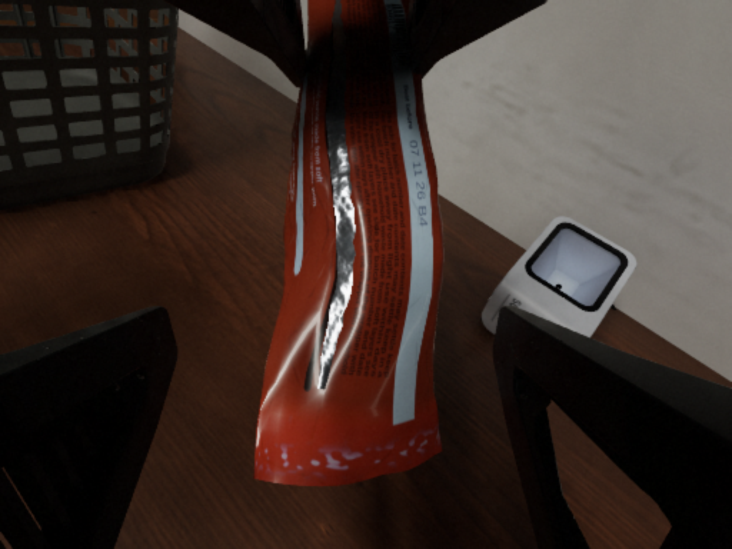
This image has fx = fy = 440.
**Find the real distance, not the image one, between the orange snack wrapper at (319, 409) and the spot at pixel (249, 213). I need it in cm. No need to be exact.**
Approximately 40 centimetres.

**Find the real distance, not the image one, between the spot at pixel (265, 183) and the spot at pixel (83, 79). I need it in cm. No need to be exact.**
Approximately 27 centimetres.

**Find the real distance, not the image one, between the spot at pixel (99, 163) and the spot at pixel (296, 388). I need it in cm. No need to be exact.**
Approximately 41 centimetres.

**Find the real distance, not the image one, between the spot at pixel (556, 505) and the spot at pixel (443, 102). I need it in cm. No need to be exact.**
Approximately 56 centimetres.

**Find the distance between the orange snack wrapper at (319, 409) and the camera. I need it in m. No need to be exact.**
Estimated at 0.11 metres.

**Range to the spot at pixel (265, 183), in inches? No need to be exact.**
Somewhere near 21 inches.

